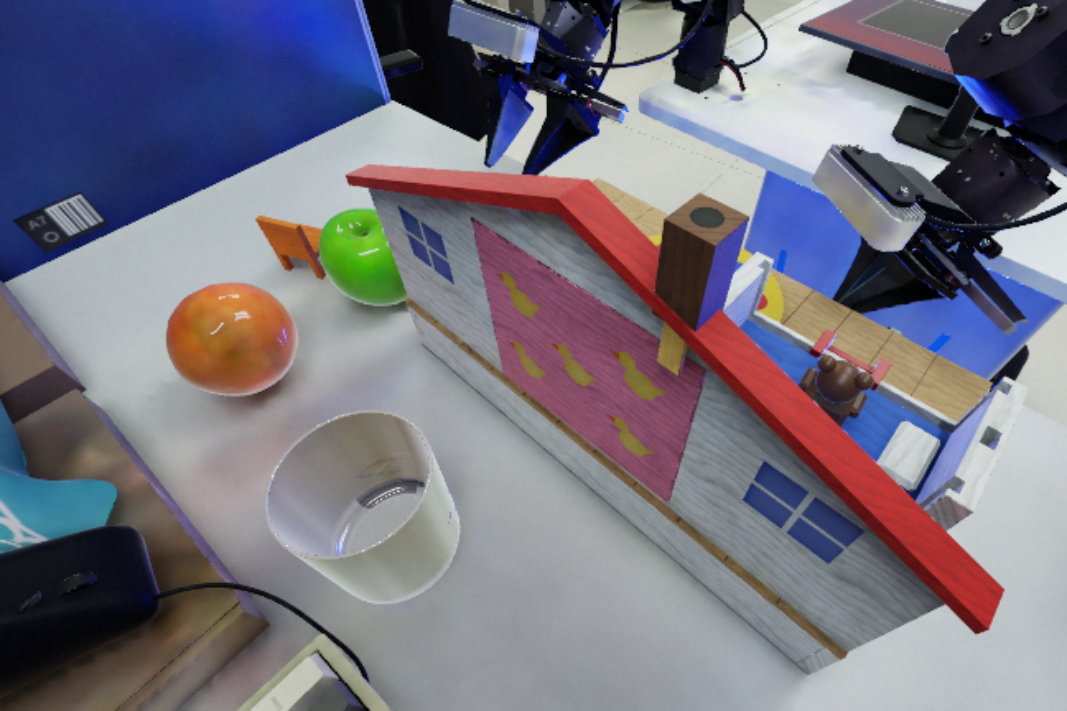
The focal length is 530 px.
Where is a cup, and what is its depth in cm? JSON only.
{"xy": [366, 524], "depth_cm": 32.9}
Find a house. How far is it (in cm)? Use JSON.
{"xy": [717, 468], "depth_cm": 22.7}
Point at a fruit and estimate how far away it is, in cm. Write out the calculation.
Location: (259, 331)
Edge pixels: (232, 283), (232, 394)
Size in pixels = 394 − 283 = 111 px
Real size ≈ 7.7 cm
Distance from the camera = focal length × real size ÷ size in pixels = 530 × 7.7 ÷ 111 = 36.8 cm
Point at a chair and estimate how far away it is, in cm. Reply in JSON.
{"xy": [300, 242], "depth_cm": 44.3}
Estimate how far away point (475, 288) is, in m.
0.29
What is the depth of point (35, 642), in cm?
23.5
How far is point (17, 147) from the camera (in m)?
0.44
